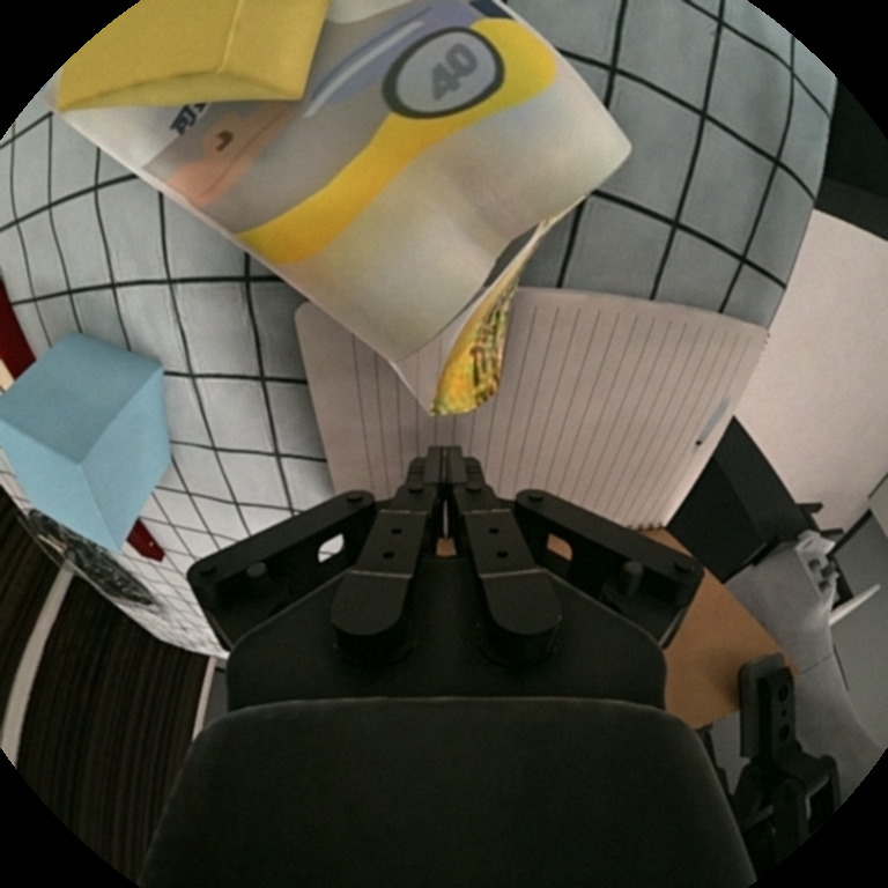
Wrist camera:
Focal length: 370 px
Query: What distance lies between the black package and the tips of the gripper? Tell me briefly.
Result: Around 16.9 in to the black package.
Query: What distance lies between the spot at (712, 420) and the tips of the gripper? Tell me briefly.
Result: Around 5.5 in to the spot at (712, 420).
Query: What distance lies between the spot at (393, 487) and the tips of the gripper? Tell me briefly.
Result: Around 1.7 in to the spot at (393, 487).
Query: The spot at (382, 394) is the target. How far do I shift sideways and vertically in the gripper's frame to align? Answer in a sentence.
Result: Go 1.0 in to the left and 1.2 in up.
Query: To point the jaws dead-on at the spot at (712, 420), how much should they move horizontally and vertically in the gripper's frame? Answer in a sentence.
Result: To line the gripper up with the spot at (712, 420) in its own frame, it should move 5.4 in to the right and 0.8 in up.
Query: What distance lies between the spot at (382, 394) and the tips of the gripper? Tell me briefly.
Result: Around 1.6 in to the spot at (382, 394).
